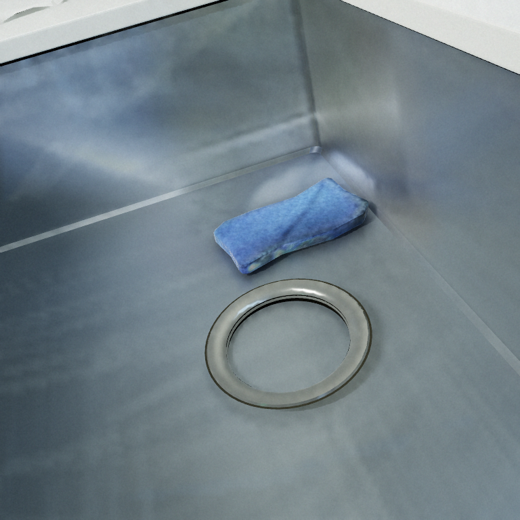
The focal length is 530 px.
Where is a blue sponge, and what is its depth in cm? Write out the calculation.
Location: (300, 212)
Edges: (226, 252), (358, 195)
Size in the image = √((358 − 226)² + (252 − 195)²) = 144 px
Physical size ≈ 13.0 cm
Depth = focal length × physical size / size in the image = 530 × 13.0 / 144 = 47.8 cm
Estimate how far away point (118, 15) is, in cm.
46.5
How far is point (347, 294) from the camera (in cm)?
38.2
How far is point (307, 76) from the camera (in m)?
0.541
